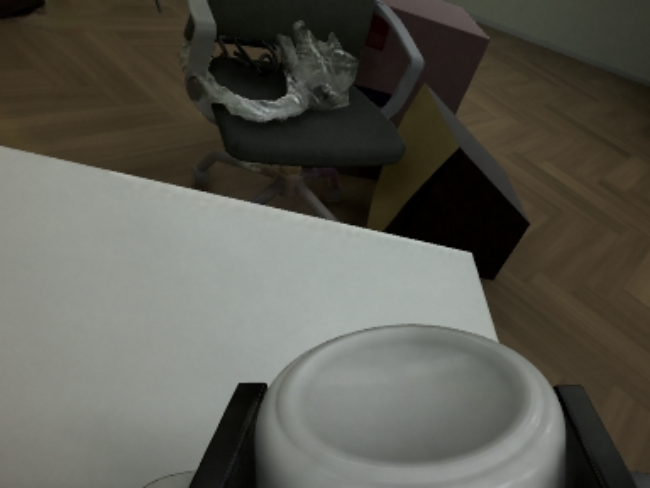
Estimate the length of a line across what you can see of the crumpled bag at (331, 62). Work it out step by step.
Real span ≈ 15.6 cm
Endpoints: (299, 67), (358, 59)
Apparent span = √((358 − 299)² + (67 − 59)²) = 60 px
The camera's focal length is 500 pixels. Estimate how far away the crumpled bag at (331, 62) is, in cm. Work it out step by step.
Distance from the camera = focal length × real span / apparent span = 500 × 15.6 / 60 = 130.0 cm
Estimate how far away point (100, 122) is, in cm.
166.2
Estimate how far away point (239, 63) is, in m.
1.258
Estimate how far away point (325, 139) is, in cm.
121.0
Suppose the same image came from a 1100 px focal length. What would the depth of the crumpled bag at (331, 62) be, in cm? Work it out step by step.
Distance from the camera = focal length × real span / apparent span = 1100 × 15.6 / 60 = 286.0 cm
